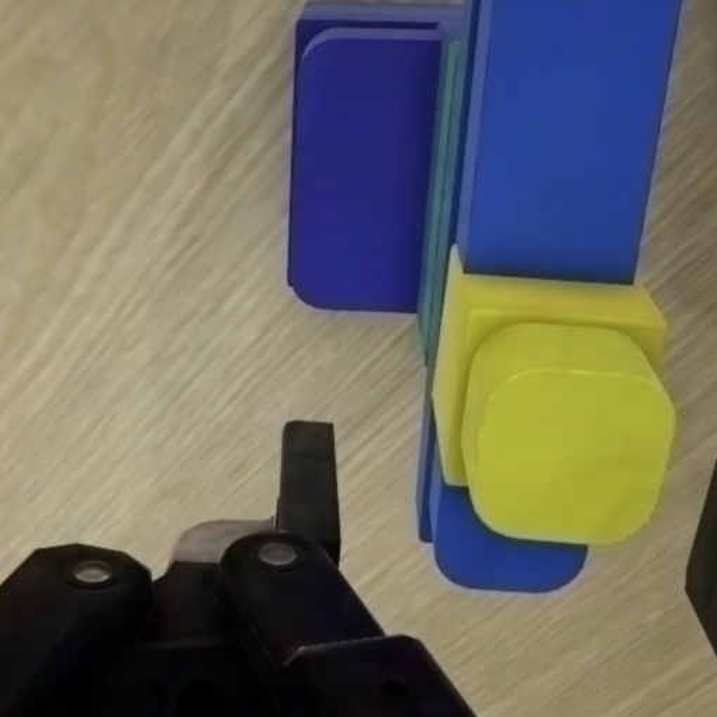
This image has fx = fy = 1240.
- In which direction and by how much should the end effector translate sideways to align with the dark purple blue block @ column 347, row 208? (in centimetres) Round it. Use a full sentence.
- The sideways correction needed to align the end effector with the dark purple blue block @ column 347, row 208 is 2 cm to the left.
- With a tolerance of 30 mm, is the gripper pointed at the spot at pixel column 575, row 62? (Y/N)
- N.
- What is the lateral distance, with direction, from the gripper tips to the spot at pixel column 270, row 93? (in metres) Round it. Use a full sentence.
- Laterally, the spot at pixel column 270, row 93 lies away from the gripper tips by 0.04 m to the left.
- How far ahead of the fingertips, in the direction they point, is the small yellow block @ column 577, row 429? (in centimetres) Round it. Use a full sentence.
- The small yellow block @ column 577, row 429 lies ahead of the gripper tips, along the gripper axis, by 1 cm.
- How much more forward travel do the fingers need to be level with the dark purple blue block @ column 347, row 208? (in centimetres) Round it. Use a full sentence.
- The axial distance from the jaws to the dark purple blue block @ column 347, row 208 is 12 cm.
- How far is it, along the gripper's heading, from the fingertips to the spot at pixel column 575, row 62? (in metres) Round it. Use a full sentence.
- Along the gripper's pointing direction, the spot at pixel column 575, row 62 lies ahead of the fingertips by 0.05 m.
